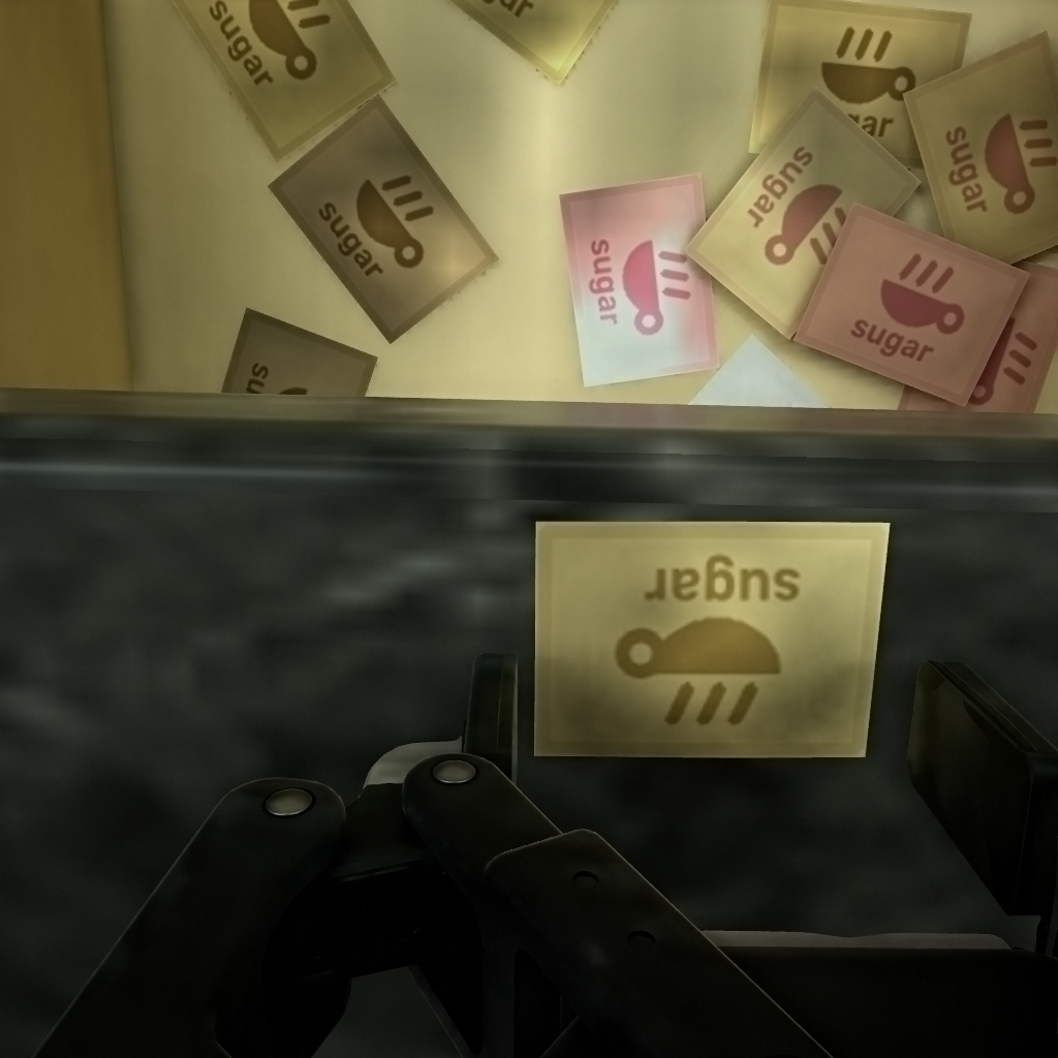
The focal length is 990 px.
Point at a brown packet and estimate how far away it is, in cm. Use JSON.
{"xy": [341, 200], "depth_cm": 29.6}
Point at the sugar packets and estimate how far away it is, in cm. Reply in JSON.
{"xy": [835, 215], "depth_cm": 29.4}
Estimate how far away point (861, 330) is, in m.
0.30
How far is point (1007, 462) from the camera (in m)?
0.17
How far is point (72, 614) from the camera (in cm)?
16.9
